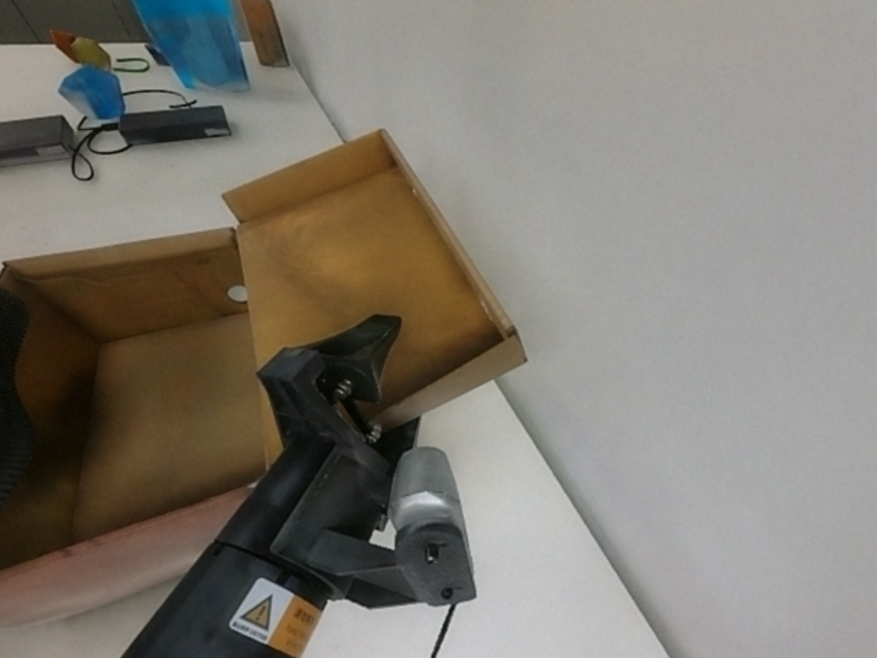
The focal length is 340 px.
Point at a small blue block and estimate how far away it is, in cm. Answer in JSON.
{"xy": [94, 99], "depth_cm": 74.4}
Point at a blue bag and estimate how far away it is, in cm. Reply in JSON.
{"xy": [204, 62], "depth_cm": 86.0}
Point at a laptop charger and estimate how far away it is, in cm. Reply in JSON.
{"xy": [136, 127], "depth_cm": 70.3}
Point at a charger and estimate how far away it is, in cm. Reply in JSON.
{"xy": [41, 146], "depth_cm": 63.7}
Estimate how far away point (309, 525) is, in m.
0.14
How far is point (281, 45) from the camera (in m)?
1.04
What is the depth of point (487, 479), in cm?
38.2
